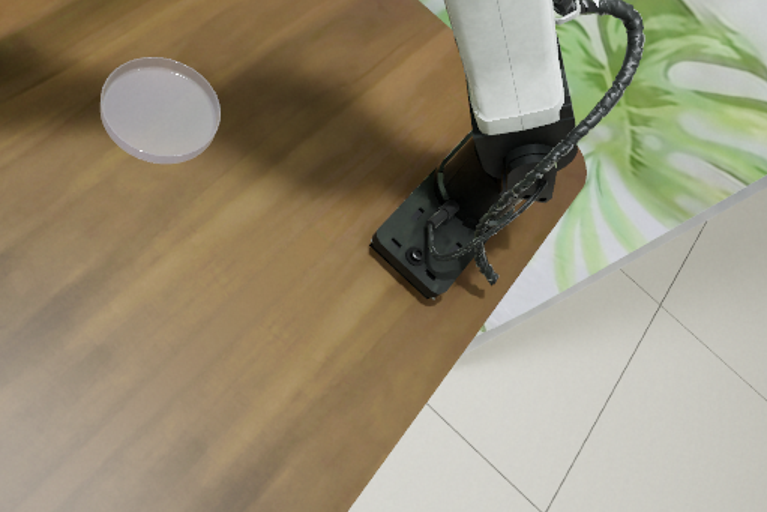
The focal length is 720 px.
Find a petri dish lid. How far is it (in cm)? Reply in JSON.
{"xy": [177, 129], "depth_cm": 56.2}
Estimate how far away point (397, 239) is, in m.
0.549
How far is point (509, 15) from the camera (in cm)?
37.5
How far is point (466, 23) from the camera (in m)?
0.381
